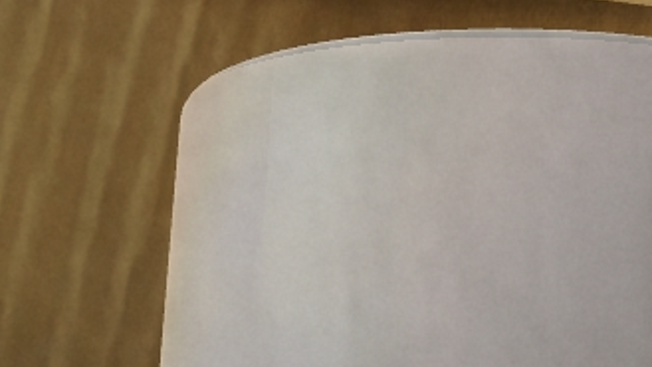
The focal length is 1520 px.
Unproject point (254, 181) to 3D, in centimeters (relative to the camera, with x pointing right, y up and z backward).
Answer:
(-0.6, 0.0, -14.0)

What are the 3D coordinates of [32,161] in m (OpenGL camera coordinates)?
(-0.046, 0.003, -0.249)

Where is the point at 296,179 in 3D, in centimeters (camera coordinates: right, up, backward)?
(-0.3, 0.0, -13.6)

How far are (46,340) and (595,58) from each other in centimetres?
13.8

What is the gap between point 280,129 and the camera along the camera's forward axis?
139 mm

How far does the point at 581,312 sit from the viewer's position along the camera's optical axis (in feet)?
0.415

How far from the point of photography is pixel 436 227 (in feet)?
0.424

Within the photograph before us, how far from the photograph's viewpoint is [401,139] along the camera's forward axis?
0.132m

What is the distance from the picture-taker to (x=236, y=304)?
13.9 centimetres

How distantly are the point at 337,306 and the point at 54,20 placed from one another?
0.133 meters

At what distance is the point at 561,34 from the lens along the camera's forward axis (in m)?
0.133

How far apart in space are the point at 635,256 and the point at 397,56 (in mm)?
27

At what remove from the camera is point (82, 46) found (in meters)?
0.251

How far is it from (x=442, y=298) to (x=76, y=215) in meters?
0.130

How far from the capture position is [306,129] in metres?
0.137

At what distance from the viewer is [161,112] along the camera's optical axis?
0.814ft
